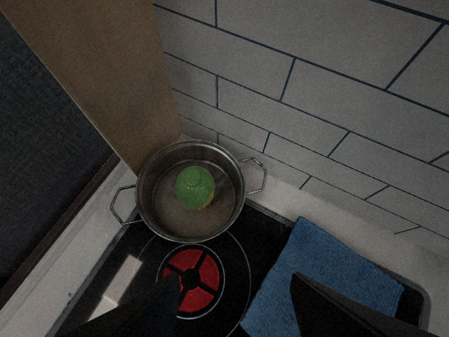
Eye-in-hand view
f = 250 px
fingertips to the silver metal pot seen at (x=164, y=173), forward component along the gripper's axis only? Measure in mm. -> 157 mm ahead.
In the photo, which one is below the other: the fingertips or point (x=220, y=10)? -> The fingertips appear below point (x=220, y=10) in the photo.
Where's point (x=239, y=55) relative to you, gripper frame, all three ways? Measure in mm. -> It's 5 mm right, 72 mm up and 105 mm forward.
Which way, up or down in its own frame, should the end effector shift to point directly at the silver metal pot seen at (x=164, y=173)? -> For pointing at the silver metal pot seen at (x=164, y=173), the required vertical shift in the gripper's own frame is down.
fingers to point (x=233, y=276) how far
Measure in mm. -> Point (x=233, y=276) is 130 mm away.
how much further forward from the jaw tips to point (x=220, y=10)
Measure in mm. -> Still 96 mm.
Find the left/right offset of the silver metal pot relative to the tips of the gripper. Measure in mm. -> Roughly 68 mm left for the silver metal pot.
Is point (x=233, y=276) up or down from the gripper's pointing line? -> In the gripper's frame, pointing straight at point (x=233, y=276) requires the gripper to move down.
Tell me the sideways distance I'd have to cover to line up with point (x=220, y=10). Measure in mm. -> Should be 7 mm left.
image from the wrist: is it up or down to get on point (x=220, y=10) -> Up in the wrist-cam view.
